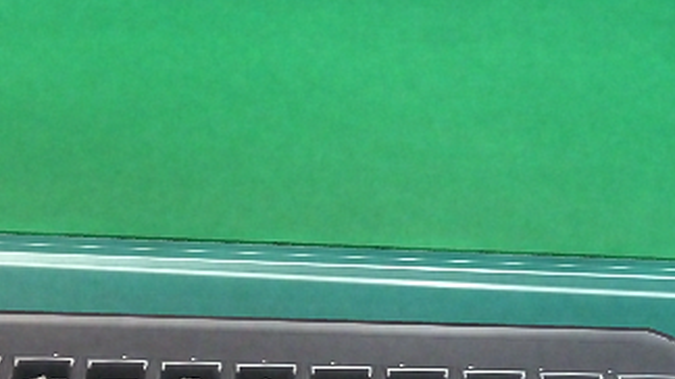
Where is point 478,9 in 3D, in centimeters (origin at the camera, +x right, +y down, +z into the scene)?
(4.2, -5.4, 33.5)

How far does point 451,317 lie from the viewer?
264 millimetres

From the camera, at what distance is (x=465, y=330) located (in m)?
0.222

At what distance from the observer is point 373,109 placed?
1.029ft

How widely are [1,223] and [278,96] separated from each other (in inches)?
3.31

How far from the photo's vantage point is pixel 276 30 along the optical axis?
0.330 meters

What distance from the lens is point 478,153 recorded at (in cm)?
30.6

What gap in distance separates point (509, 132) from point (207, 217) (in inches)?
3.39

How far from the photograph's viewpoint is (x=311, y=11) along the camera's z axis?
1.097 ft

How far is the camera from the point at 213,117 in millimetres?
311

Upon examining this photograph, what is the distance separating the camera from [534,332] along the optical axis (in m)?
0.222

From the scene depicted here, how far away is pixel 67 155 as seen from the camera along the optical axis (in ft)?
0.996

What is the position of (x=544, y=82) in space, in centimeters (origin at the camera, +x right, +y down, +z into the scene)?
(5.8, -3.0, 32.0)

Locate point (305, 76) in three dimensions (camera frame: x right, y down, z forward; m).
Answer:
(-0.009, -0.033, 0.320)
